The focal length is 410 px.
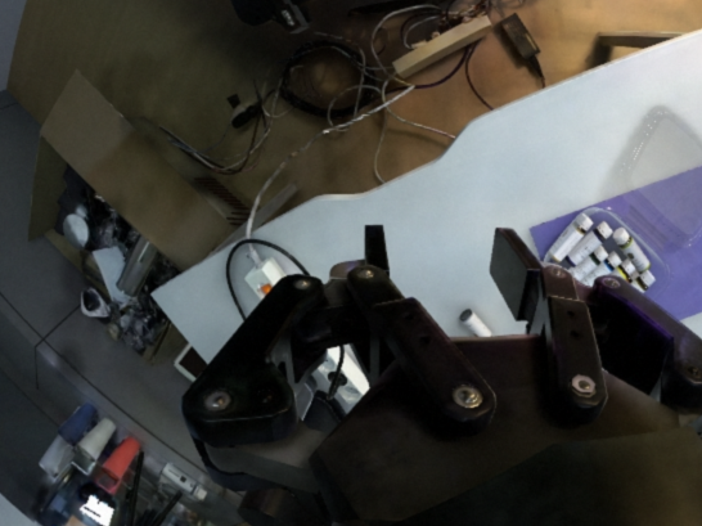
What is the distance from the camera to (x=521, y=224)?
1.796 ft

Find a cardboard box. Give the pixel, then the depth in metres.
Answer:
(153, 212), 1.059 metres

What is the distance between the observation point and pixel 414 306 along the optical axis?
0.099 metres

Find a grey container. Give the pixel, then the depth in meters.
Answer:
(58,455), 1.046 meters

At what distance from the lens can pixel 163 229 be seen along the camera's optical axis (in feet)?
3.511

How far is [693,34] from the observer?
0.340 m

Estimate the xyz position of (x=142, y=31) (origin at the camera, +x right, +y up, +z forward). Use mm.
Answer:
(-804, 894, 1279)

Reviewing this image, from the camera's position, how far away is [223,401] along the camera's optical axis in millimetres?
76

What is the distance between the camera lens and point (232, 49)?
1.250 m

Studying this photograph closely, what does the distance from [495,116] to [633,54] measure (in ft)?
0.688

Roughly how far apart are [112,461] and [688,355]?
1461mm

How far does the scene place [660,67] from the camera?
14.96 inches

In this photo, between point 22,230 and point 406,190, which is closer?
point 406,190

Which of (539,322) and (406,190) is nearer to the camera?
(539,322)

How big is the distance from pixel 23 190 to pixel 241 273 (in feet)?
4.714

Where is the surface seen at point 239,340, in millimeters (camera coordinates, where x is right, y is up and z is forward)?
(-26, -18, 94)

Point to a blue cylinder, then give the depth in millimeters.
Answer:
[85, 413], 1120 millimeters

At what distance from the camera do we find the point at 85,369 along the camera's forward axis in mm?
1195

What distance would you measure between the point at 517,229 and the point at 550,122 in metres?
0.160

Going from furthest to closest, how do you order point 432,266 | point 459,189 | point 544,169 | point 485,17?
point 485,17, point 432,266, point 459,189, point 544,169
